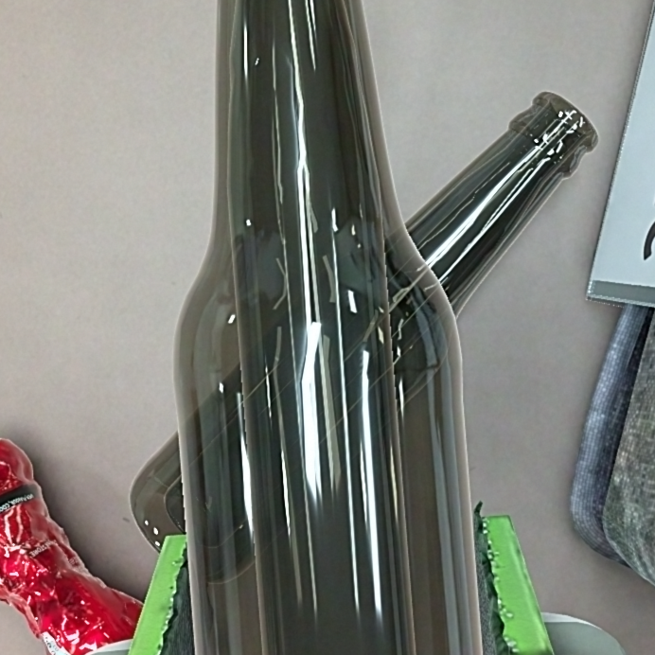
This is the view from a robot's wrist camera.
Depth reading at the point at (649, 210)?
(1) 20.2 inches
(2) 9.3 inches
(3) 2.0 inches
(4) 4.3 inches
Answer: 2
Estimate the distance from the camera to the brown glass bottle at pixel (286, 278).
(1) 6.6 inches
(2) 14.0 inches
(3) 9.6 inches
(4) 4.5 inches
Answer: 4
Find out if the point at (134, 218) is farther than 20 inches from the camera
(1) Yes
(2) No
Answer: 2
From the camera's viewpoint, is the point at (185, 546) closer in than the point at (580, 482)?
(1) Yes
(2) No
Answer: 1
